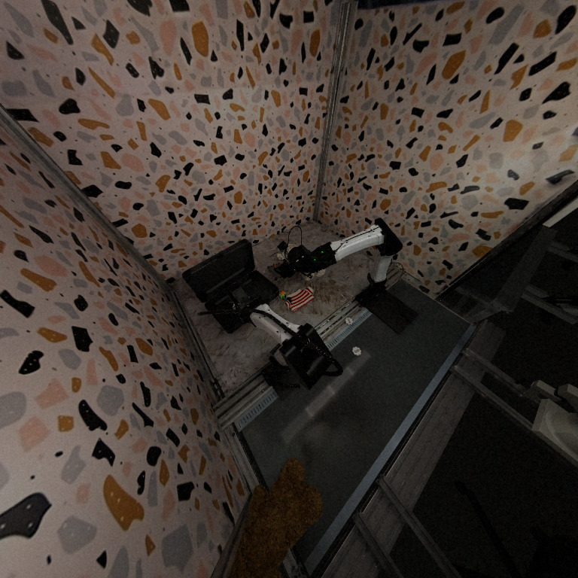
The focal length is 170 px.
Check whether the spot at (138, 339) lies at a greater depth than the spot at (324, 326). no
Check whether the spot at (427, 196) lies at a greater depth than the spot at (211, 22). yes
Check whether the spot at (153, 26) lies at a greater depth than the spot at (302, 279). no
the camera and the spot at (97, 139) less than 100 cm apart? yes
